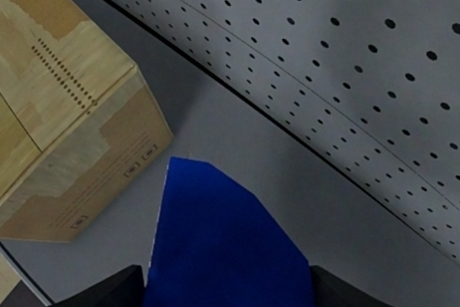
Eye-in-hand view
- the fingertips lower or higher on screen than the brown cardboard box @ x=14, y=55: lower
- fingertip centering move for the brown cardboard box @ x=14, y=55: 14 cm to the left, 6 cm up
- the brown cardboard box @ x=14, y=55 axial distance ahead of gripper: 13 cm
